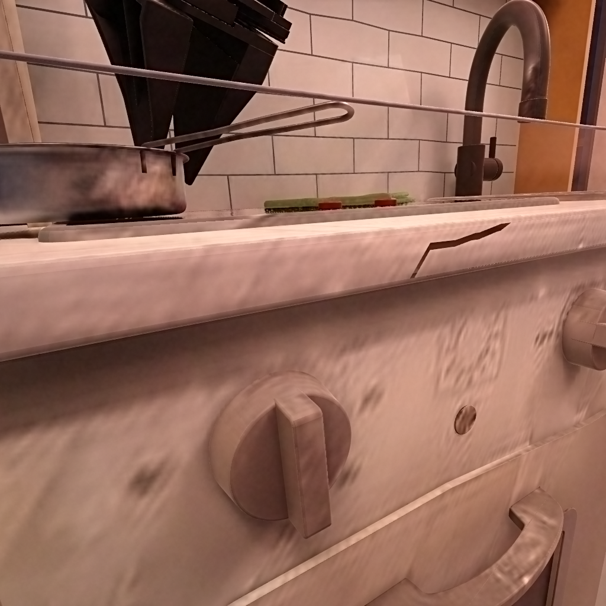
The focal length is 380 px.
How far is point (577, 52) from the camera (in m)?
0.48
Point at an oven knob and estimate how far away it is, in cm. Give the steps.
Pixel: (273, 442)
Opposite edges: (261, 520), (297, 370)
Size in pixels = √((297 − 261)² + (520 − 370)²) = 154 px
True size ≈ 4.2 cm
Distance = focal length × true size ÷ size in pixels = 380 × 4.2 ÷ 154 = 10.4 cm
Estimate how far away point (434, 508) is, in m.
0.16
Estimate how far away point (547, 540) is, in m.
0.18
